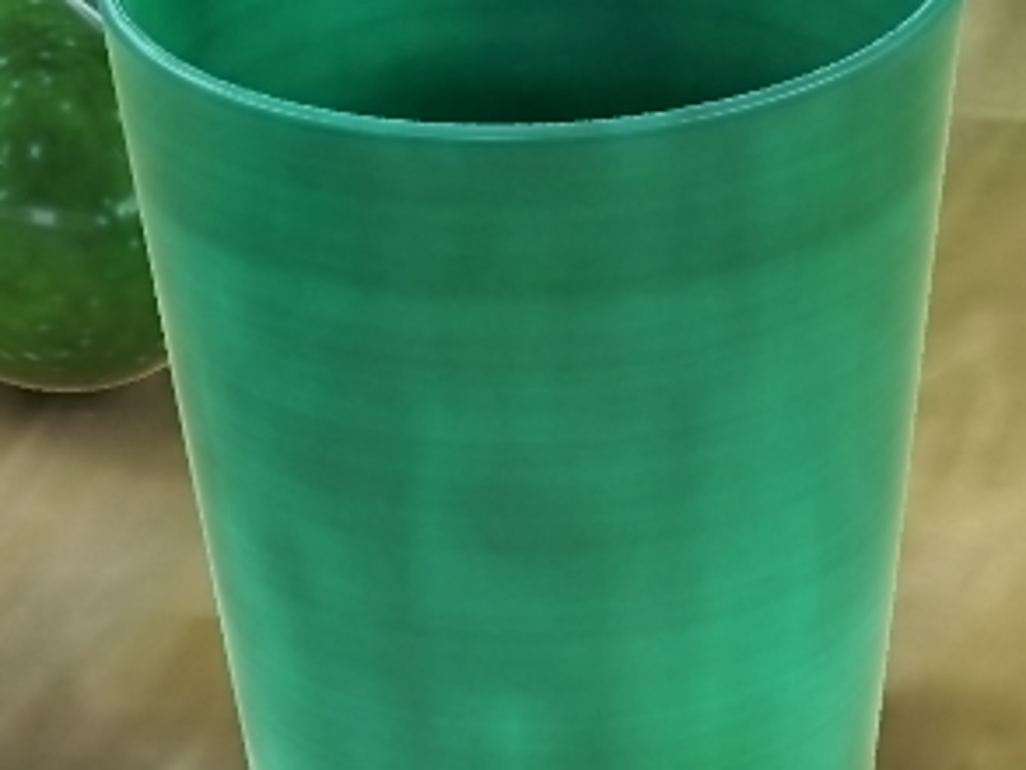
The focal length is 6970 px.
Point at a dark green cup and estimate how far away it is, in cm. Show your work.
Position in the image: (400, 75)
Edges: (154, 278), (930, 278)
Span in pixels = 930 - 154 = 776 px
True span ≈ 6.6 cm
Depth = focal length · true span / span in pixels = 6970 · 6.6 / 776 = 59.3 cm
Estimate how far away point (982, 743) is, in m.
0.64
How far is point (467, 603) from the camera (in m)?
0.59
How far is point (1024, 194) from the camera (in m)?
0.74
